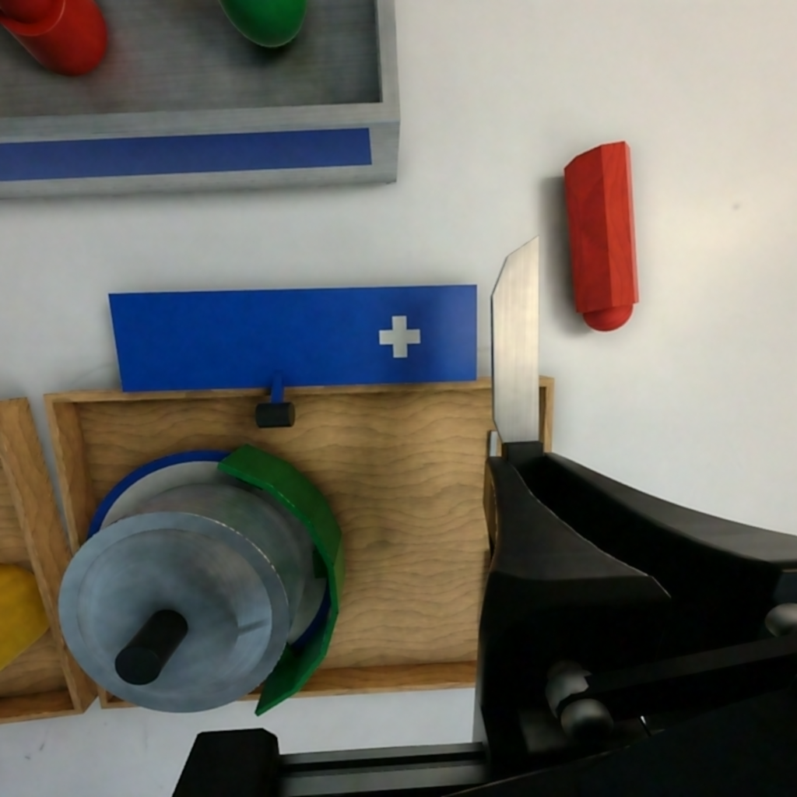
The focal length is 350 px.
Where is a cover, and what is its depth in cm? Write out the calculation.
Pixel: (222, 581)
Edge pixels: (129, 511), (247, 693)
Size in pixels = √((247 − 129)² + (693 − 511)²) = 217 px
True size ≈ 9.4 cm
Depth = focal length × true size ÷ size in pixels = 350 × 9.4 ÷ 217 = 15.2 cm
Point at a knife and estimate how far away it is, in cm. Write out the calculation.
Pixel: (519, 438)
Edge pixels: (491, 370), (538, 369)
Size in pixels = √((538 − 491)² + (370 − 369)²) = 47 px
True size ≈ 1.5 cm
Depth = focal length × true size ÷ size in pixels = 350 × 1.5 ÷ 47 = 11.2 cm
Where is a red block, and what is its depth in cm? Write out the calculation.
Pixel: (591, 214)
Edge pixels: (596, 146), (607, 331)
Size in pixels = √((607 − 596)² + (331 − 146)²) = 185 px
True size ≈ 7.7 cm
Depth = focal length × true size ÷ size in pixels = 350 × 7.7 ÷ 185 = 14.6 cm
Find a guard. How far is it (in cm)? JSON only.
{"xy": [296, 664], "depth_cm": 17.7}
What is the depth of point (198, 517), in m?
0.140
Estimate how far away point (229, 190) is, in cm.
16.4
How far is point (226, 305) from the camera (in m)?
0.153
